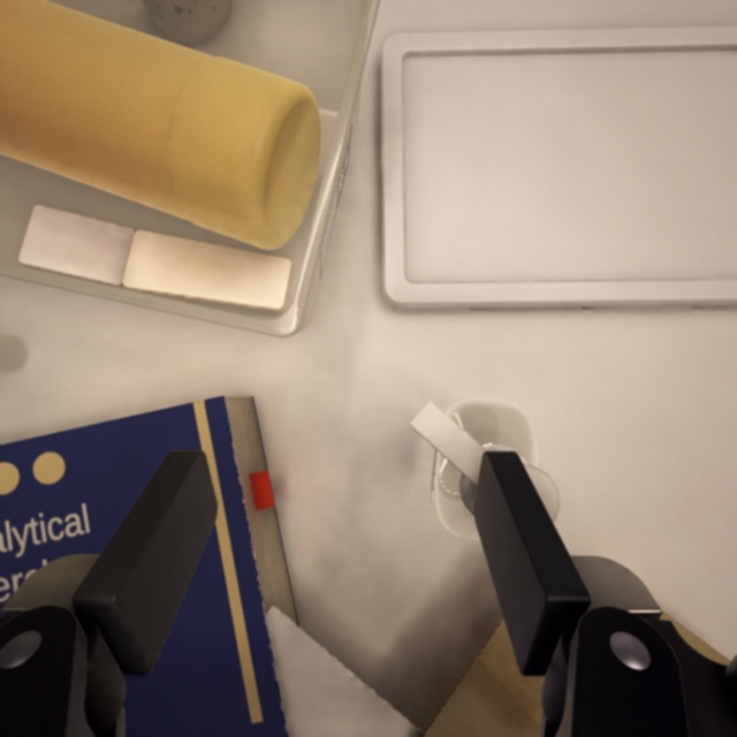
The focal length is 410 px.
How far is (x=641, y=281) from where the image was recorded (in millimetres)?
268

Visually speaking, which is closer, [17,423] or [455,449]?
[455,449]

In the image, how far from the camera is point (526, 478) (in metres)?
0.083

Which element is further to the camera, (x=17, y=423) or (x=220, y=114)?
(x=17, y=423)

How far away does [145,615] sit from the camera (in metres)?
0.069

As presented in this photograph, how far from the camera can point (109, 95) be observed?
202mm

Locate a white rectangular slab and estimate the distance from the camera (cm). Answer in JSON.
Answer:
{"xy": [613, 158], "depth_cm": 28.0}

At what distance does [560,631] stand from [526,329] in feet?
0.794

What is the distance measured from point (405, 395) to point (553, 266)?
132mm

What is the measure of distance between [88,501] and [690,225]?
0.417 meters

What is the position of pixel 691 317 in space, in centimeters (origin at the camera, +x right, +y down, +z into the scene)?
(22.3, -3.5, 28.1)

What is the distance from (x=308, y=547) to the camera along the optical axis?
27.3cm

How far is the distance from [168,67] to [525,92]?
22.9 centimetres

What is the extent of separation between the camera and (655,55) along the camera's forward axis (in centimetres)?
28.5

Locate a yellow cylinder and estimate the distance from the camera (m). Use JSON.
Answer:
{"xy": [119, 126], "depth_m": 0.206}

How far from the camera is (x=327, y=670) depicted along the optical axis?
22.3 cm

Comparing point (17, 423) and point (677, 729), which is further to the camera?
point (17, 423)

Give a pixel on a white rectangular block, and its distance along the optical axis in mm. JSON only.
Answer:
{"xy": [205, 275], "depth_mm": 276}

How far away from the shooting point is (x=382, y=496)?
0.275 m

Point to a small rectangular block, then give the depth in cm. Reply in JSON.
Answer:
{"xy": [53, 235], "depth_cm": 28.5}

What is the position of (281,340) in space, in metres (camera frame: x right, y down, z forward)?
(-0.061, -0.020, 0.284)
